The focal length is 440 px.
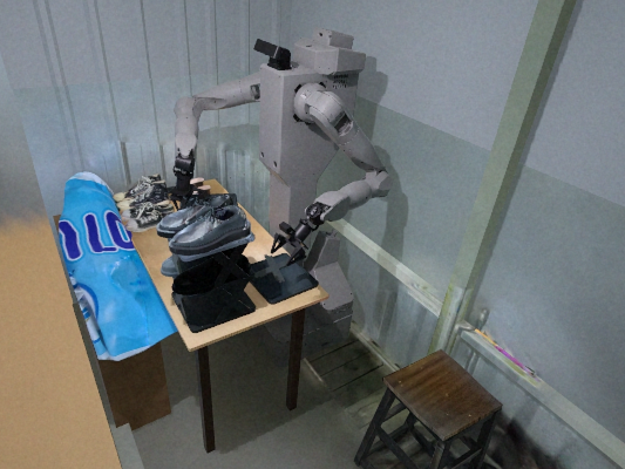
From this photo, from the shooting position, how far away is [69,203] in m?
2.079

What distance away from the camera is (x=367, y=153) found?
1.823 m

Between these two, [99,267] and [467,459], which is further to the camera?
[99,267]

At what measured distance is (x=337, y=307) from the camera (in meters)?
2.377

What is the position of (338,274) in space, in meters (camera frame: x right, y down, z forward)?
(0.144, 0.226, 2.456)

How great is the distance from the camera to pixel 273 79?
1.726 metres

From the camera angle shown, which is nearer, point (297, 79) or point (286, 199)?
point (297, 79)

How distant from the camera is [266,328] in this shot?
7.646 ft

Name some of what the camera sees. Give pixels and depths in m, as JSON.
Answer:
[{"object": "dark tray", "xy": [291, 289], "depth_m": 1.823}, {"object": "blue plastic sheet", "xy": [111, 263], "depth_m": 1.897}, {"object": "black low-top sneaker", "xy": [133, 211], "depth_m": 2.170}, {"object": "wooden stool", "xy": [455, 398], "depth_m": 1.655}, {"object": "black leather shoe", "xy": [198, 242], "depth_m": 1.410}, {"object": "tall black shoe rack", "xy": [195, 306], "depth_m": 1.687}]

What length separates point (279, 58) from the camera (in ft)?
5.371

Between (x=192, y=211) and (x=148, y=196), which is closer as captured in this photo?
(x=192, y=211)

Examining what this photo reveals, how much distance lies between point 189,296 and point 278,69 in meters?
0.925

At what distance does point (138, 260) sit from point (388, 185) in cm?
117.7

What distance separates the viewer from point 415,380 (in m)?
1.709

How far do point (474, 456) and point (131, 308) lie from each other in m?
1.512

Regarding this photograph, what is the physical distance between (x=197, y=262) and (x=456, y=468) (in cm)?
127.2

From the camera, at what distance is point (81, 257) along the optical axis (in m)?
1.878

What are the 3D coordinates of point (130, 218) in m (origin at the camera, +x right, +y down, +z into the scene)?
(-0.904, -0.079, 2.148)
